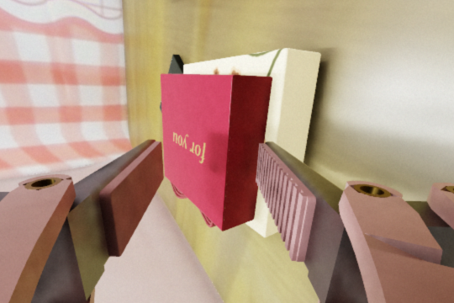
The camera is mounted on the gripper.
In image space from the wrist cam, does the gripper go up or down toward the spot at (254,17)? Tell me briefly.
Go up to aim at the spot at (254,17).
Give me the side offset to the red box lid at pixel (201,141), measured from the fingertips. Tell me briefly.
It comes to 0.005 m to the left.
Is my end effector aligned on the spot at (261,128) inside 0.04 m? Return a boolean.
True
